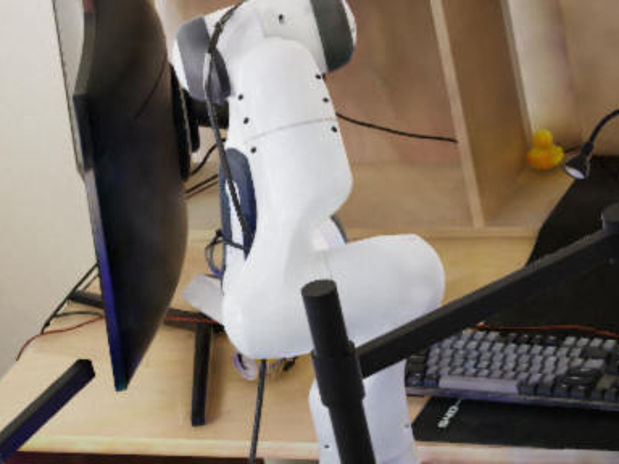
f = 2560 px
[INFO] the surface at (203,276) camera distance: 11.3 ft
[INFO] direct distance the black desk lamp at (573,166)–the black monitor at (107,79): 2.0 ft
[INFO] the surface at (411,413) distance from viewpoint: 11.1 ft
